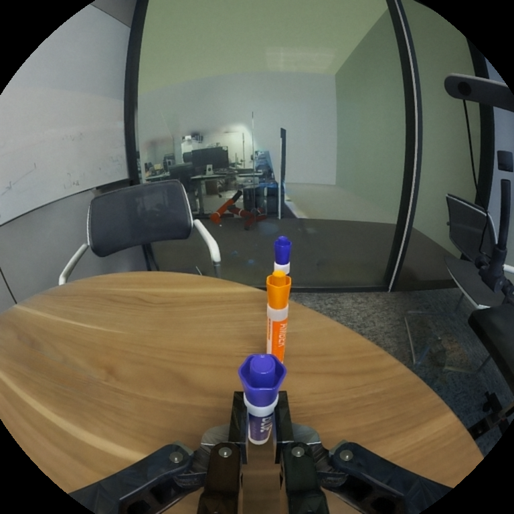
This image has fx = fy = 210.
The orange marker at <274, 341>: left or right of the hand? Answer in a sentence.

The answer is right.

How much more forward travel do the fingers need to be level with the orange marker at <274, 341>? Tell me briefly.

The orange marker at <274, 341>: 76 millimeters.

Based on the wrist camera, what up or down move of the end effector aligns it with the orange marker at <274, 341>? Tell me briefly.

Roughly 3 millimeters up.

